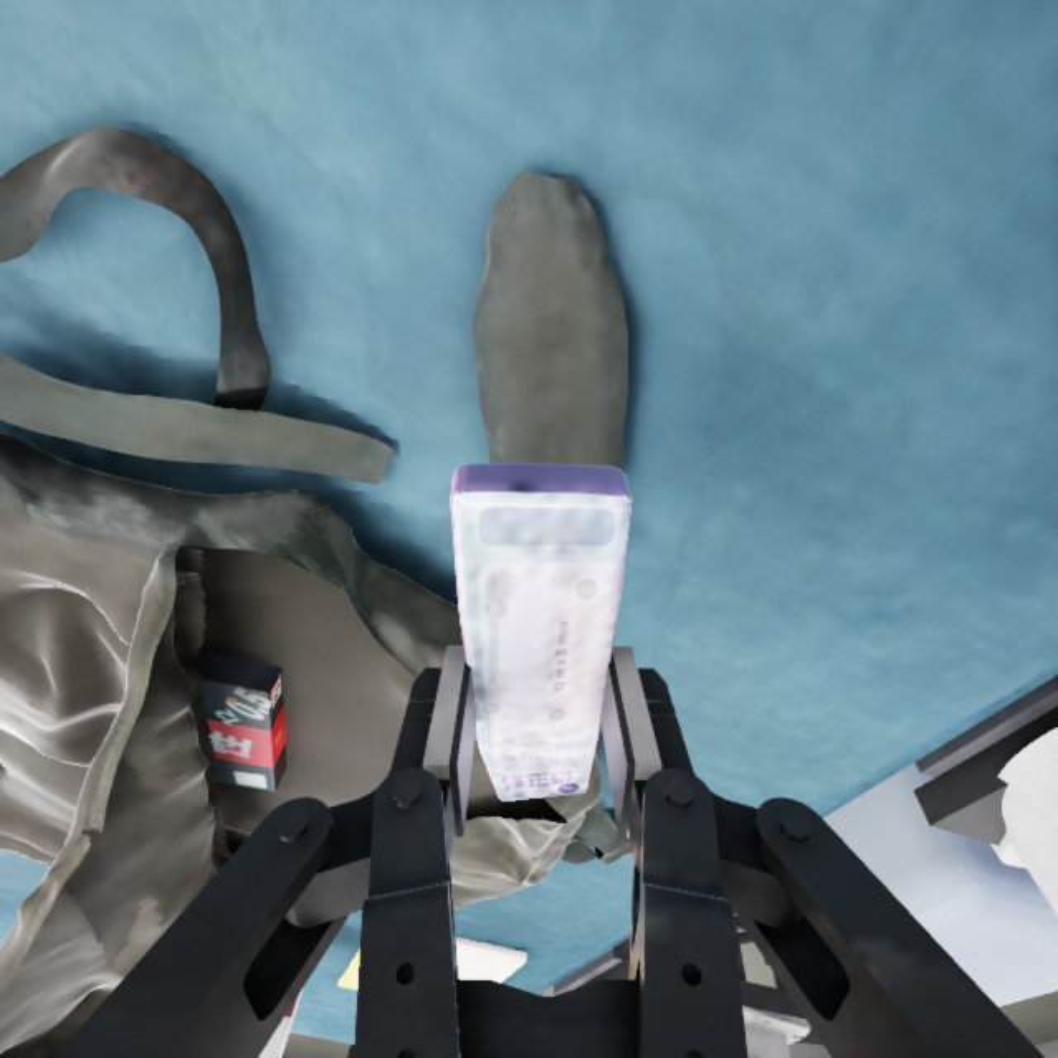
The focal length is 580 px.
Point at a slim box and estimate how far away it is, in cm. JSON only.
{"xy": [543, 675], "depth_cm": 13.5}
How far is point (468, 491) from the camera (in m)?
0.10
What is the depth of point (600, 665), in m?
0.13
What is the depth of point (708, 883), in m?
0.09
